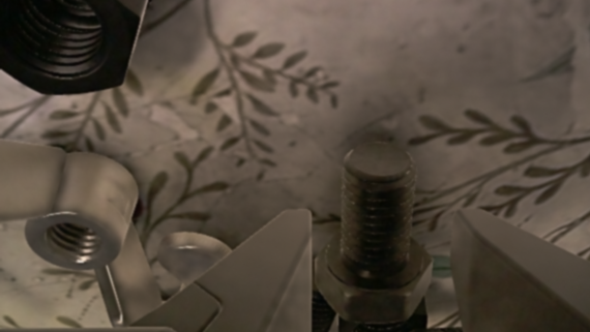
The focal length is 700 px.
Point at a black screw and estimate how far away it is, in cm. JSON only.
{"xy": [392, 274], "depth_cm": 14.1}
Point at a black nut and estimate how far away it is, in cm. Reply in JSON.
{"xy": [66, 59], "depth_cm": 9.9}
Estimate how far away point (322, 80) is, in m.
0.129
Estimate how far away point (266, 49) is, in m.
0.124
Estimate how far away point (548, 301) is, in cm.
7.5
